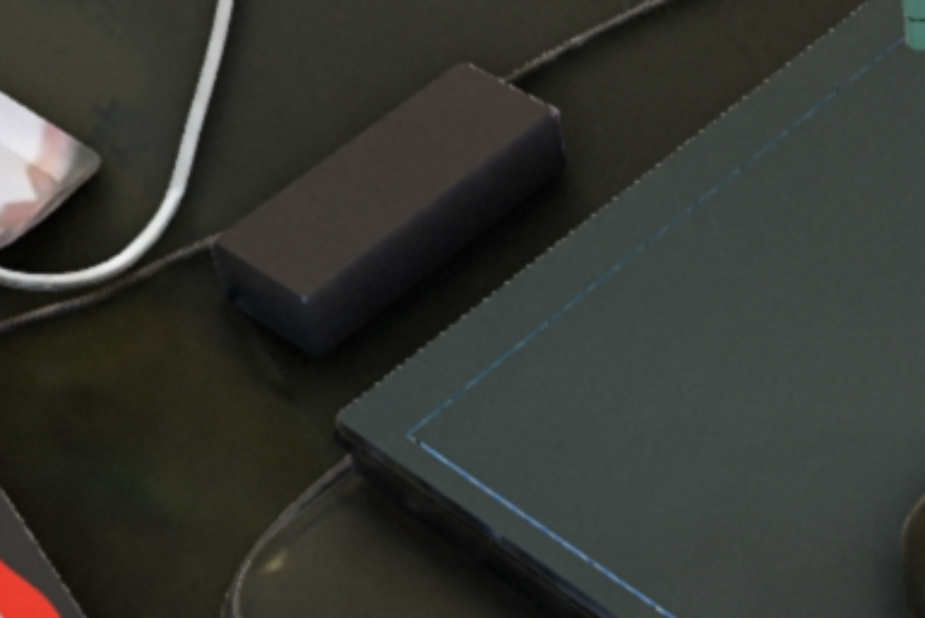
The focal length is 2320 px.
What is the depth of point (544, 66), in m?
0.766
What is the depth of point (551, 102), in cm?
75.2
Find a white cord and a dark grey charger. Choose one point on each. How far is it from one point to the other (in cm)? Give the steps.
White cord: at (3, 275), depth ≈ 68.0 cm
Dark grey charger: at (284, 280), depth ≈ 66.7 cm
Difference across the image ≈ 8.4 cm
Depth difference = 68.0 - 66.7 = 1.3 cm
Distance = √(difference across the image² + depth difference²) = √(8.4² + 1.3²) = 8.5 cm
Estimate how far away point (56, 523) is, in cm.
64.1
